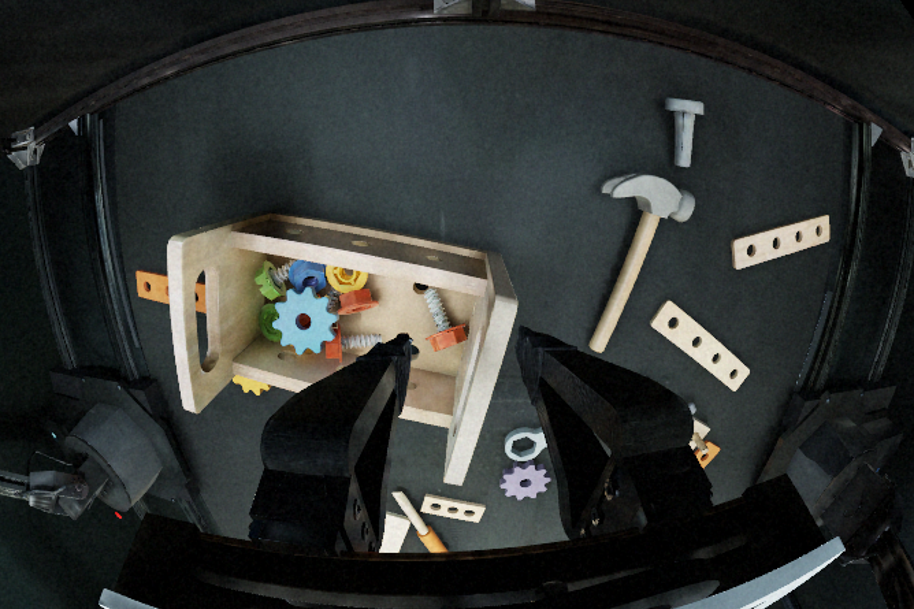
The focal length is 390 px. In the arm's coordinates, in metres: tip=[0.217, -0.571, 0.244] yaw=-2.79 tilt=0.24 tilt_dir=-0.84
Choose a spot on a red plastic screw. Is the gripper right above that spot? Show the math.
Red plastic screw: at (442, 325)
Going straight down, the gripper lands at: (467, 255)
Gap right in the image ≈ -0.019 m
Gap up in the image ≈ -0.051 m
Image right, in the arm's axes = (cos(yaw), sin(yaw)) = (cos(-2.79), sin(-2.79)) = (-0.939, -0.344)
Image up, in the arm's axes = (-sin(yaw), cos(yaw)) = (0.344, -0.939)
Move = gap right · image right + gap up · image up = -0.019 · (-0.939, -0.344) + (-0.051) · (0.344, -0.939) = (0.000, 0.054) m
Target = tip + move = (0.217, -0.571) + (0.000, 0.054) = (0.217, -0.517) m
Distance to move = √(0.000² + 0.054²) = 0.054 m
Lined up (within 0.02 m)? 0.054 ≥ 0.02, so no
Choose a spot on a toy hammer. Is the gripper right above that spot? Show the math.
Toy hammer: at (653, 207)
Going straight down, the gripper lands at: (467, 255)
Gap right in the image ≈ 0.142 m
Gap up in the image ≈ 0.046 m
Image right, in the arm's axes = (cos(yaw), sin(yaw)) = (cos(-2.79), sin(-2.79)) = (-0.939, -0.344)
Image up, in the arm's axes = (-sin(yaw), cos(yaw)) = (0.344, -0.939)
Move = gap right · image right + gap up · image up = 0.142 · (-0.939, -0.344) + 0.046 · (0.344, -0.939) = (-0.118, -0.092) m
Target = tip + move = (0.217, -0.571) + (-0.118, -0.092) = (0.099, -0.663) m
Distance to move = √((-0.118)² + (-0.092)²) = 0.150 m
Lined up (within 0.02 m)? 0.150 ≥ 0.02, so no
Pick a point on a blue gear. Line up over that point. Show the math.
Blue gear: at (322, 314)
Going straight down, the gripper lands at: (467, 255)
Gap right in the image ≈ -0.110 m
Gap up in the image ≈ -0.038 m
Image right, in the arm's axes = (cos(yaw), sin(yaw)) = (cos(-2.79), sin(-2.79)) = (-0.939, -0.344)
Image up, in the arm's axes = (-sin(yaw), cos(yaw)) = (0.344, -0.939)
Move = gap right · image right + gap up · image up = -0.110 · (-0.939, -0.344) + (-0.038) · (0.344, -0.939) = (0.090, 0.074) m
Target = tip + move = (0.217, -0.571) + (0.090, 0.074) = (0.307, -0.497) m
Distance to move = √(0.090² + 0.074²) = 0.117 m
Lined up to begin with (within 0.02 m)? 0.117 ≥ 0.02, so no
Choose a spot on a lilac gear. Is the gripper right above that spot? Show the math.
Lilac gear: at (537, 475)
Going straight down, the gripper lands at: (467, 255)
Gap right in the image ≈ 0.077 m
Gap up in the image ≈ -0.229 m
Image right, in the arm's axes = (cos(yaw), sin(yaw)) = (cos(-2.79), sin(-2.79)) = (-0.939, -0.344)
Image up, in the arm's axes = (-sin(yaw), cos(yaw)) = (0.344, -0.939)
Move = gap right · image right + gap up · image up = 0.077 · (-0.939, -0.344) + (-0.229) · (0.344, -0.939) = (-0.151, 0.189) m
Target = tip + move = (0.217, -0.571) + (-0.151, 0.189) = (0.066, -0.382) m
Distance to move = √((-0.151)² + 0.189²) = 0.242 m
Lined up (within 0.02 m)? 0.242 ≥ 0.02, so no
